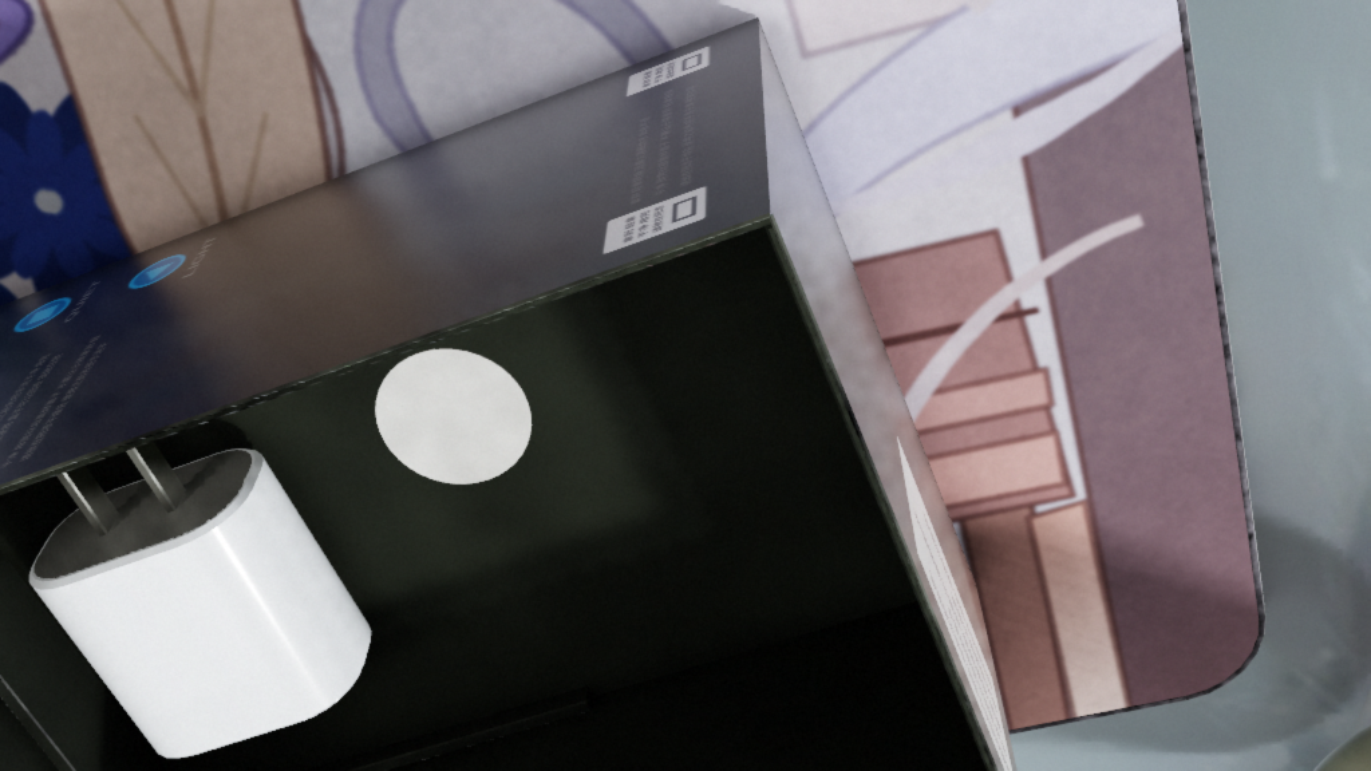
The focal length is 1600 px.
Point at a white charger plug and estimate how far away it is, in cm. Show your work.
Pixel: (194, 552)
Opposite edges: (125, 486), (278, 729)
Apparent span = sqrt((278 - 125)^2 + (729 - 486)^2) = 287 px
Real span ≈ 5.0 cm
Distance from the camera = focal length * real span / apparent span = 1600 * 5.0 / 287 = 27.9 cm
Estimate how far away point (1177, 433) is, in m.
0.278
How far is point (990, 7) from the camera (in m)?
0.240
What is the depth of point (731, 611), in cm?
29.7
